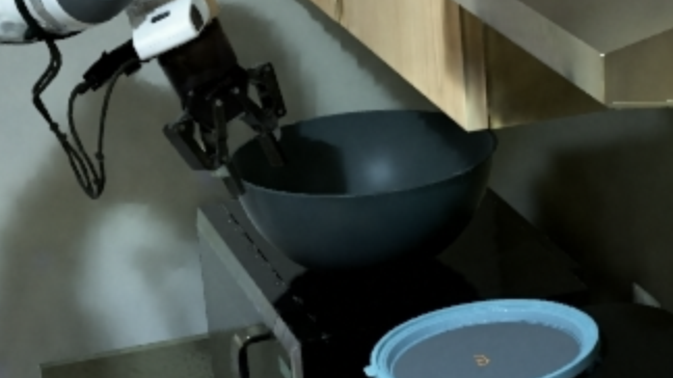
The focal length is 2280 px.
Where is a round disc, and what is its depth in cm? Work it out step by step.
Location: (518, 335)
Edge pixels: (363, 368), (600, 338)
Span in the image = √((600 - 363)² + (368 - 338)²) = 239 px
Physical span ≈ 22.9 cm
Distance from the camera = focal length · physical span / span in the image = 2280 · 22.9 / 239 = 218.5 cm
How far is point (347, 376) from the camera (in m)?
2.36
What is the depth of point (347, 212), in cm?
235.7
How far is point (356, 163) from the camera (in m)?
2.62
